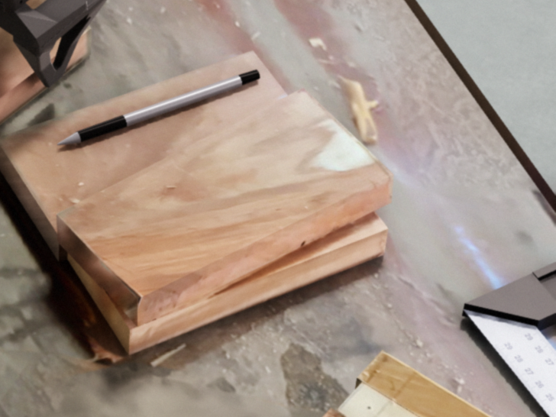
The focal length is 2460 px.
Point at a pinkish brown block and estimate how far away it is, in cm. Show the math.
Pixel: (177, 218)
Edges: (88, 274), (358, 139)
Span in pixels = sqrt((358 - 88)^2 + (274 - 139)^2) = 302 px
Real span ≈ 18.5 cm
Distance = focal length * real span / span in pixels = 2460 * 18.5 / 302 = 150.7 cm
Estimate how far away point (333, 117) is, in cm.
148.1
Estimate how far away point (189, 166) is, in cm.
145.3
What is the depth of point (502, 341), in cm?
140.8
